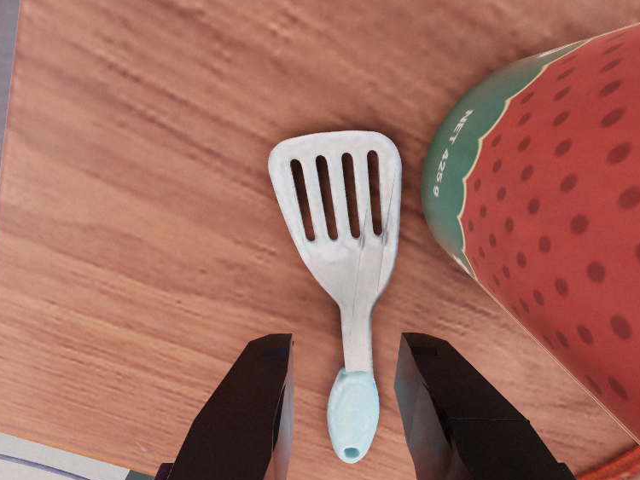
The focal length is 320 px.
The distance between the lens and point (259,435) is 56 mm.
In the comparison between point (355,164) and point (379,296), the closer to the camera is point (355,164).
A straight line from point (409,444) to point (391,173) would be 71 mm long.
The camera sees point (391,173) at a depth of 89 mm.
